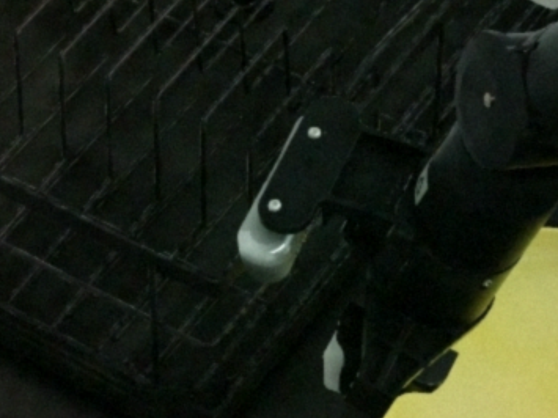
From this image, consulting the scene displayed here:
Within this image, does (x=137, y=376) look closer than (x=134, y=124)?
Yes

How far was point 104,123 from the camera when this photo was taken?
1.679 m

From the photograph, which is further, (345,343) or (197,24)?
(197,24)

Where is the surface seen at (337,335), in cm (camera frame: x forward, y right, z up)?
(143.0, 2.7, -5.8)

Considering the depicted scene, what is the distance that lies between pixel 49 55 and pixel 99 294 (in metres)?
0.235

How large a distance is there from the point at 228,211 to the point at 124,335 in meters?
0.098

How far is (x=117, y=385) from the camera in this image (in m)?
1.559

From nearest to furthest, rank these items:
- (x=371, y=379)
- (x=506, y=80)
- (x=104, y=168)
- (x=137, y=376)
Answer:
(x=506, y=80) < (x=371, y=379) < (x=137, y=376) < (x=104, y=168)

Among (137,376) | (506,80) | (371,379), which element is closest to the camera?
(506,80)

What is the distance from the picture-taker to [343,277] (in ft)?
5.301

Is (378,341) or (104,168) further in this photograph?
(104,168)

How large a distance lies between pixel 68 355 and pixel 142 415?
0.161 feet

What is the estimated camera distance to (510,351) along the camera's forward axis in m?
1.585

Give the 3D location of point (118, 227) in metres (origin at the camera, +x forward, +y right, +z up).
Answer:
(1.633, -0.084, -0.010)

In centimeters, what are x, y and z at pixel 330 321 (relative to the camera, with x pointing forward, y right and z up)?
(160.5, 2.7, -5.8)

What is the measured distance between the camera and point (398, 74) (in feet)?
5.080

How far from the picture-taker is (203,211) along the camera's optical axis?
5.228 feet

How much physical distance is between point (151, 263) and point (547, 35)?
28.2 centimetres

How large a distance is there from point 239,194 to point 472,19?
0.595 feet

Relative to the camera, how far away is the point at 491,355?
1.583 meters

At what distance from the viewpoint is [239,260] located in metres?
1.465

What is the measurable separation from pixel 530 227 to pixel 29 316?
325 mm

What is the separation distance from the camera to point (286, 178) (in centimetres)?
139.3
